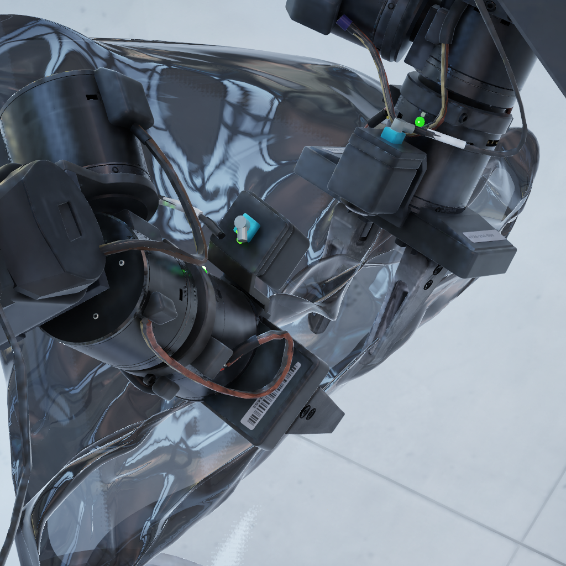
**Depth estimate for the spot at (412, 199), please. (in m) A rough figure will do.**
0.9 metres

**Q: distance between the spot at (533, 520) and the spot at (332, 416)? (in m) A rough figure will do.**
0.5 metres

**For this image, determine the depth of the spot at (532, 352). (in m) A rough figure will do.**
1.4 metres

**Identify whichever of the spot at (107, 197) and the spot at (453, 305) lies farther from the camera.**
the spot at (453, 305)

